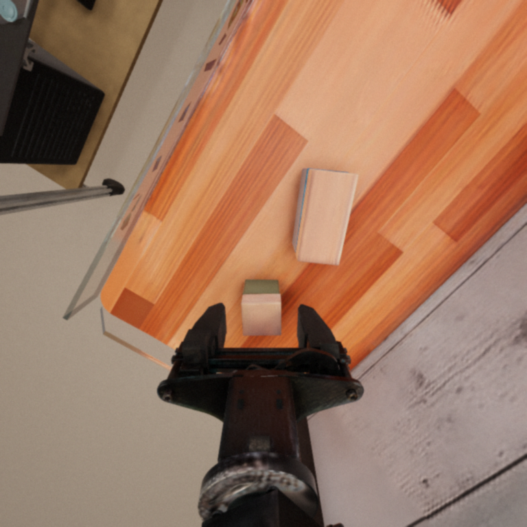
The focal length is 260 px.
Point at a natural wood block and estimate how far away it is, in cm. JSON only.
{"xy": [331, 224], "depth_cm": 16.7}
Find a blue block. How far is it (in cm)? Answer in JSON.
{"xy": [303, 176], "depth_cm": 18.4}
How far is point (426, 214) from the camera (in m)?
0.207
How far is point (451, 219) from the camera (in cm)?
20.9
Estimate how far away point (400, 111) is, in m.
0.183
